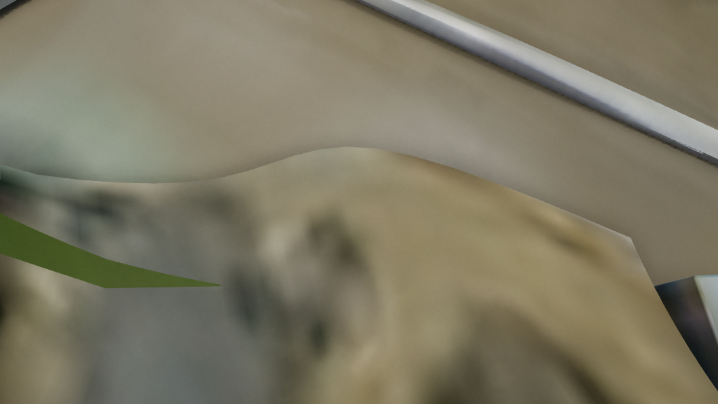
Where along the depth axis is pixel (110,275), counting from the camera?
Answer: 1.7 centimeters
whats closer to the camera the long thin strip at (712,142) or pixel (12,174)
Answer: pixel (12,174)
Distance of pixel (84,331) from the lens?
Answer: 8.9 centimeters
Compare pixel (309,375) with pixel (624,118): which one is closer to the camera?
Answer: pixel (309,375)
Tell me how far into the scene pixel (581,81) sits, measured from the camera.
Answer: 17.0 centimeters
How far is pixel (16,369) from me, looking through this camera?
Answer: 7.9 centimeters
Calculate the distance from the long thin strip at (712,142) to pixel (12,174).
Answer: 21.4 centimeters
